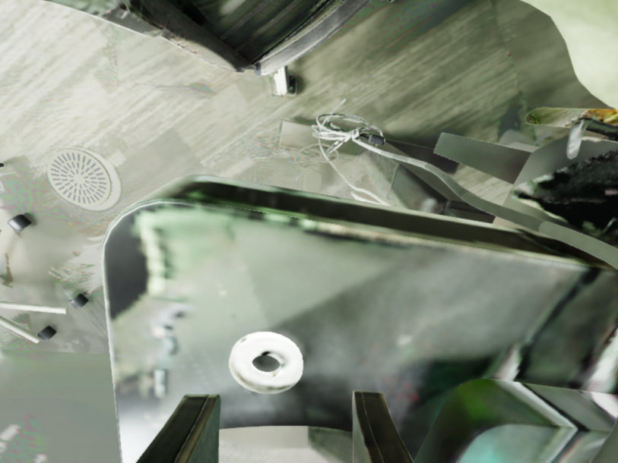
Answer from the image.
1. Is the gripper's aim off the washer located at [288, 357] by no more than 3 centimeters?
A: No
B: Yes
B: Yes
2. Is the target, the spot at pixel [404, 352], left or right of where the fingers are?
A: left
B: right
B: right
3. The spot at pixel [277, 374] within 3 centimeters of the fingers' ends?
A: No
B: Yes
B: Yes
4. What side-to-side motion aligns the claw with the spot at pixel [103, 8]?
A: 7 centimeters right
B: 7 centimeters left
B: 7 centimeters left
